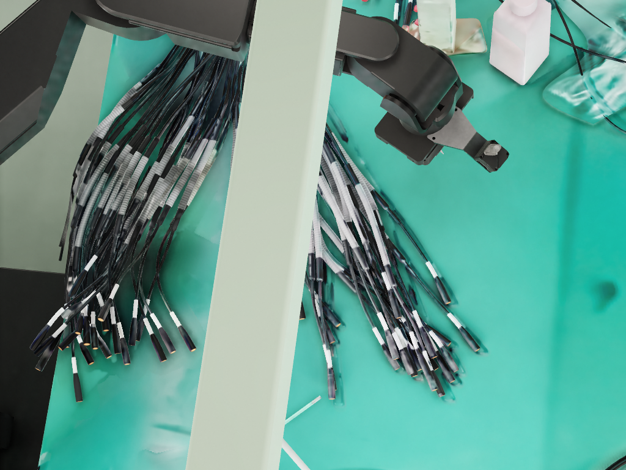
Input: Say which is nearer to the lens: pixel 228,288 or pixel 155,188.
A. pixel 228,288
B. pixel 155,188
Output: A
Input: Okay, pixel 57,347 versus the clear plastic bag at 565,92: which one's closer to the camera?
A. pixel 57,347
B. the clear plastic bag at 565,92
Output: B
Input: Length of the straight line joining the clear plastic bag at 565,92 and pixel 532,3?
A. 0.18m
B. 0.39m
C. 0.09m
D. 0.82m
Output: A
Input: I want to know how far the pink plastic bottle at 515,52 is from pixel 155,188.
A. 0.30m
B. 0.20m
C. 0.45m
D. 0.13m
Output: C
Input: Pixel 28,33 and pixel 425,374: distance?
A. 0.57m
B. 0.29m
Output: A
Input: How much distance separates the camera from the pink plastic bottle at 515,52?
A. 5.59m
B. 1.60m
C. 10.45m
D. 2.99m
Output: B
